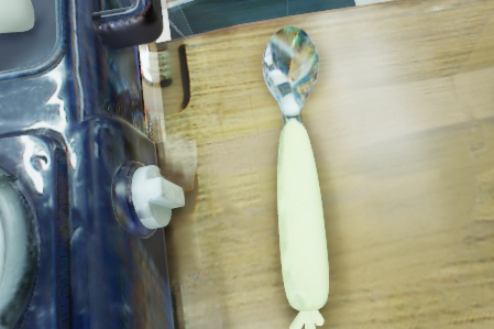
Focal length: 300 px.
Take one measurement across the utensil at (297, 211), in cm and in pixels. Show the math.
Physical size: about 14.9 cm
Edges: (289, 26), (303, 324)
Apparent size = sqrt((303 - 289)^2 + (324 - 26)^2) = 298 px
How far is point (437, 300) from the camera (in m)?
0.145
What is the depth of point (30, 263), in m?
0.102
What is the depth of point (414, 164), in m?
0.161
